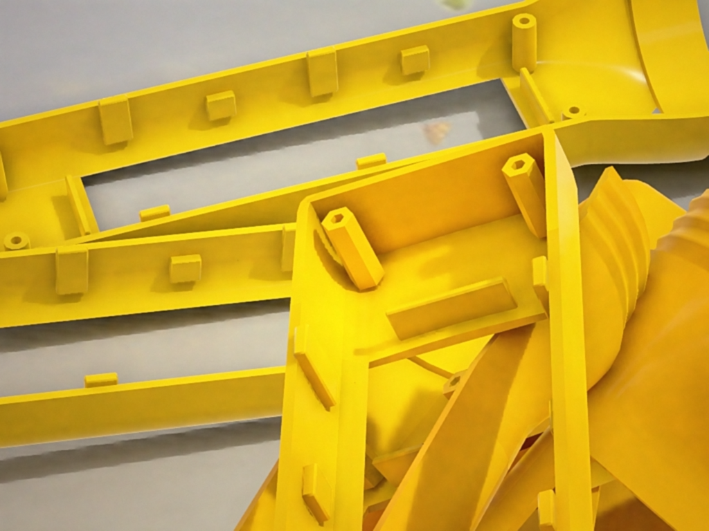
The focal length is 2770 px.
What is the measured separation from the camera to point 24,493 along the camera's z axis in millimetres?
509

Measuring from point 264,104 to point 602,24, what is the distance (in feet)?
0.249

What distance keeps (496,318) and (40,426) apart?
0.137 m

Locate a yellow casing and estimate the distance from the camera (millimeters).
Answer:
(438, 244), 407 millimeters

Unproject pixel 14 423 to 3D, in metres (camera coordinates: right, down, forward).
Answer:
(-0.061, 0.029, 0.499)

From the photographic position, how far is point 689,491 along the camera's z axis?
16.31 inches

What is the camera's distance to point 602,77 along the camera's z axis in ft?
1.935

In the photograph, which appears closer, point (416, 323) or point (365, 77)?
point (416, 323)

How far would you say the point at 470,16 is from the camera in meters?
0.576

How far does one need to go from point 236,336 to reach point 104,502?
0.049 meters

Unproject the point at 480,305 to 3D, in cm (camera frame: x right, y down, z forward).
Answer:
(1.8, 0.6, 38.9)

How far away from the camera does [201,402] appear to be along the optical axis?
506mm

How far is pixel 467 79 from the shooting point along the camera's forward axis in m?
0.582

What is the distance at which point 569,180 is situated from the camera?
0.393 metres

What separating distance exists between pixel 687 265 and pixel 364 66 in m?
0.171

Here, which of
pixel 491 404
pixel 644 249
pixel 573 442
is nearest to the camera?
pixel 573 442

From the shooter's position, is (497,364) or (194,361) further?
(194,361)

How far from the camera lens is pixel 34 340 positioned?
0.537 meters
